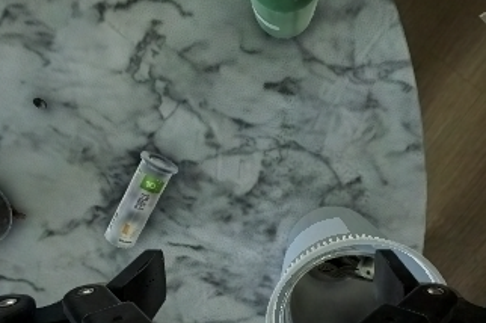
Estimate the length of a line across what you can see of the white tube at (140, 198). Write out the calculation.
Actual size ≈ 9.0 cm
Edge pixels: (117, 245), (162, 155)
Size in the image = √((162 − 117)² + (245 − 155)²) = 101 px
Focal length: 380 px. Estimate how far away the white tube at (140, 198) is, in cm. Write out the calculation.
Distance = focal length × actual size / size in the image = 380 × 9.0 / 101 = 33.9 cm
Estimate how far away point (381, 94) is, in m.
0.33
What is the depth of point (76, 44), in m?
0.32
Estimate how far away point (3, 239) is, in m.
0.36
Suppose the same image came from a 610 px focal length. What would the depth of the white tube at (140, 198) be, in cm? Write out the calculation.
Distance = focal length × actual size / size in the image = 610 × 9.0 / 101 = 54.4 cm
